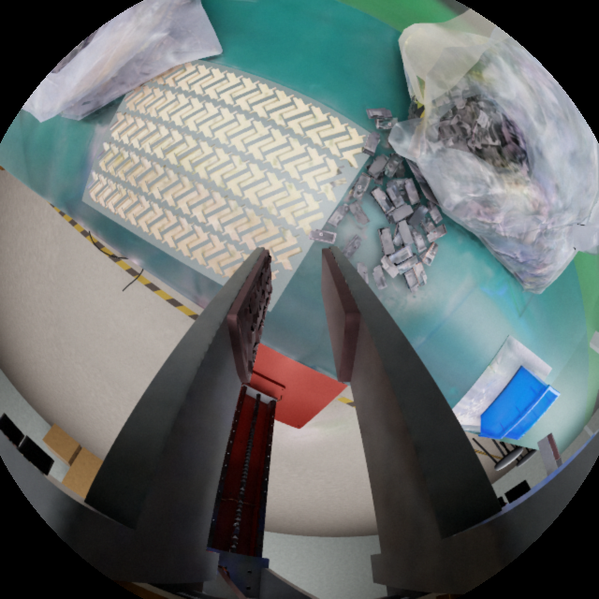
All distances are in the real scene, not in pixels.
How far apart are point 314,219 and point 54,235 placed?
1.684 meters

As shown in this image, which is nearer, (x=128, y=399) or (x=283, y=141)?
(x=283, y=141)

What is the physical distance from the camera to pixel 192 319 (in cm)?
102.1

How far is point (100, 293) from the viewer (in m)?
0.967

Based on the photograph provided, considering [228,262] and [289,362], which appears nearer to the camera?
[228,262]

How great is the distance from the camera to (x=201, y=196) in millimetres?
168

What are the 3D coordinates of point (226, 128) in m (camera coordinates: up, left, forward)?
(0.138, 0.059, 0.146)

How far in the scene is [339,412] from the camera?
1.255 metres

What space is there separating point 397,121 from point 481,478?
220mm

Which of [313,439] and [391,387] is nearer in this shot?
[391,387]

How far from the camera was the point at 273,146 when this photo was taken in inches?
6.06

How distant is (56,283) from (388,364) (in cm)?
186.4

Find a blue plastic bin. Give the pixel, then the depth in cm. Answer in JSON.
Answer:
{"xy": [529, 407], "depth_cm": 19.1}

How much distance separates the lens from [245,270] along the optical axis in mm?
67

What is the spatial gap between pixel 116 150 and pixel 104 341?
57.89 inches

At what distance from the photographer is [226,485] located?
45.0 centimetres

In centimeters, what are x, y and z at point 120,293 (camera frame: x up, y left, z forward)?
(3.2, 93.9, 96.8)

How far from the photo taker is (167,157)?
0.500ft
